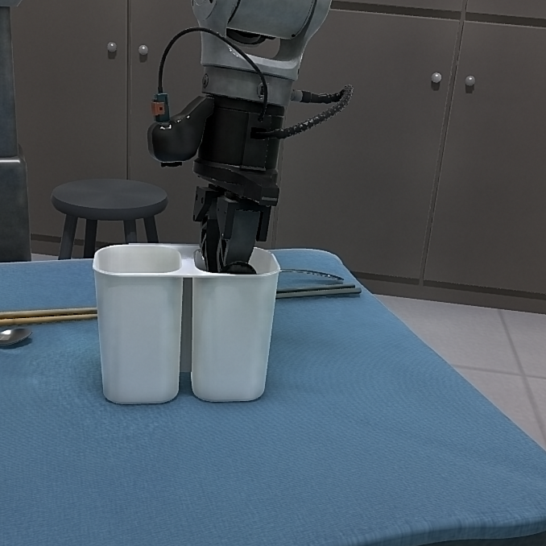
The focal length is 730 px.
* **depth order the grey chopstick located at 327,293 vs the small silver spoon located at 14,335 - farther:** grey chopstick
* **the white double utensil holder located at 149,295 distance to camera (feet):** 2
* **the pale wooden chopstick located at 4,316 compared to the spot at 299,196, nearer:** pale wooden chopstick located at 4,316
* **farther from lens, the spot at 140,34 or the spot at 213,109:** spot at 140,34
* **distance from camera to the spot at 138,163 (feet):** 7
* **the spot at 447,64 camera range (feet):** 7
